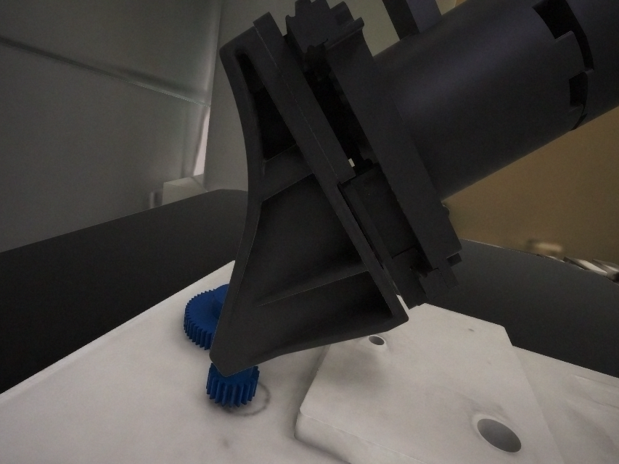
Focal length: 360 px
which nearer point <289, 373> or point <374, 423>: point <374, 423>
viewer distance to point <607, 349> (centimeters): 30.3
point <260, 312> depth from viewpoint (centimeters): 13.9
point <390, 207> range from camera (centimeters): 11.4
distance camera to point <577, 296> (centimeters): 42.3
